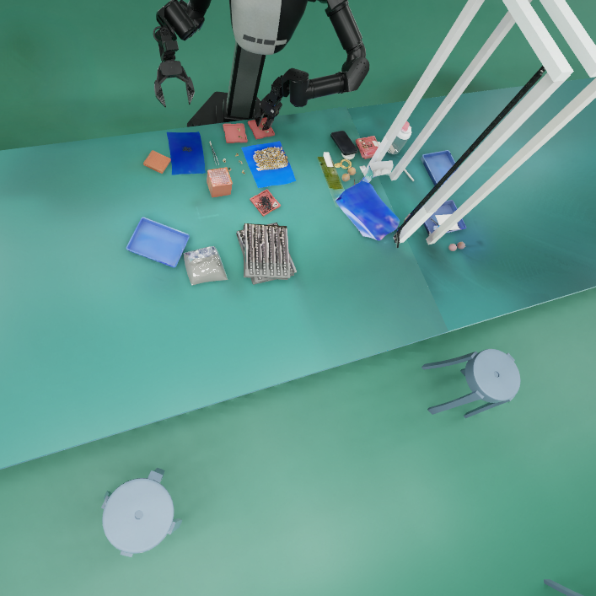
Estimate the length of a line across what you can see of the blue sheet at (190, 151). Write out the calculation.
Actual span ≈ 14.4 cm
Endpoints: (170, 154), (203, 150)
Apparent span = √((203 − 170)² + (154 − 150)²) = 33 px
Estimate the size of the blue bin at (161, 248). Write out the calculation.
Actual span ≈ 20.8 cm
Endpoints: (133, 232), (182, 251)
Apparent span = √((182 − 133)² + (251 − 232)²) = 53 px
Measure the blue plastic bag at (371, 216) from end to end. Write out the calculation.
Actual span ≈ 28.2 cm
Endpoints: (349, 188), (386, 235)
Apparent span = √((386 − 349)² + (235 − 188)²) = 60 px
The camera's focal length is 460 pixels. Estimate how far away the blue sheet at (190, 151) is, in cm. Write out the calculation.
Distance = focal length × actual span / apparent span = 460 × 14.4 / 33 = 200.7 cm
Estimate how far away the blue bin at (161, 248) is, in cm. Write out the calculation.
Distance = focal length × actual span / apparent span = 460 × 20.8 / 53 = 180.5 cm
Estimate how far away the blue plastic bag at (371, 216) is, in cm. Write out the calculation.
Distance = focal length × actual span / apparent span = 460 × 28.2 / 60 = 216.2 cm
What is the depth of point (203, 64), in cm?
322.7
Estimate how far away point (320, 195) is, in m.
2.117
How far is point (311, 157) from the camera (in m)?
2.184
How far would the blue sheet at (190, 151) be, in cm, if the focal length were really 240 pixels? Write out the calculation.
Distance = focal length × actual span / apparent span = 240 × 14.4 / 33 = 104.7 cm
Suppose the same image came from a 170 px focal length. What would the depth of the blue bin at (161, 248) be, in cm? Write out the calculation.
Distance = focal length × actual span / apparent span = 170 × 20.8 / 53 = 66.7 cm
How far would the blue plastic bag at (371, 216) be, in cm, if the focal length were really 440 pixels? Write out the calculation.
Distance = focal length × actual span / apparent span = 440 × 28.2 / 60 = 206.8 cm
